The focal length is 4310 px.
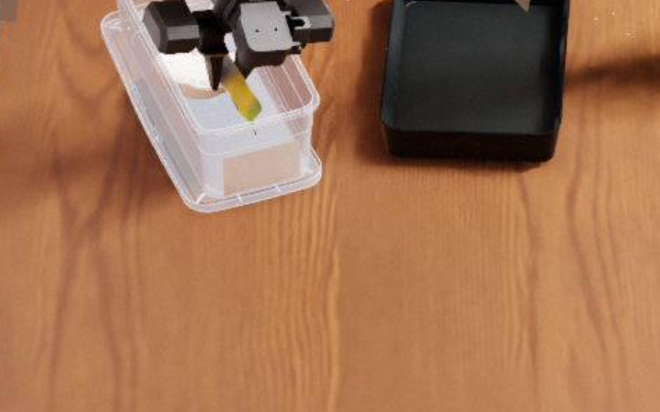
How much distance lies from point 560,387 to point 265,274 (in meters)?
0.33

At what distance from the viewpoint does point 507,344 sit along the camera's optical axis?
13.689 feet

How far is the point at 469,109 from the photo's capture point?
4.43 m

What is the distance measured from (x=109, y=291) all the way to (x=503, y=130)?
45.6 centimetres

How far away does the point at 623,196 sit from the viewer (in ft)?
14.20

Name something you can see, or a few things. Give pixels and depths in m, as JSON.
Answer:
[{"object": "clear lid", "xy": [117, 43], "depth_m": 4.516}]

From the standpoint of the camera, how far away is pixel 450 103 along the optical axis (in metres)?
4.44

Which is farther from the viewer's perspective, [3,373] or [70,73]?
[70,73]

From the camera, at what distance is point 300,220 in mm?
4312

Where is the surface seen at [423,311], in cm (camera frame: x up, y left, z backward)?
(-10.3, -9.2, -421.0)

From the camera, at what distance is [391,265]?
4.26 meters

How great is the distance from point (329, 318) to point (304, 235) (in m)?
0.12

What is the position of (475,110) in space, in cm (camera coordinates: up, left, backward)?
(9.8, -14.9, -442.7)

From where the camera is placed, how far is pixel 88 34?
14.888ft

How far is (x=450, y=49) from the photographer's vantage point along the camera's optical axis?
450.1 centimetres

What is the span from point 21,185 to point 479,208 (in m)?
0.47

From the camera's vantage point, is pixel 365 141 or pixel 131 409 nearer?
pixel 131 409
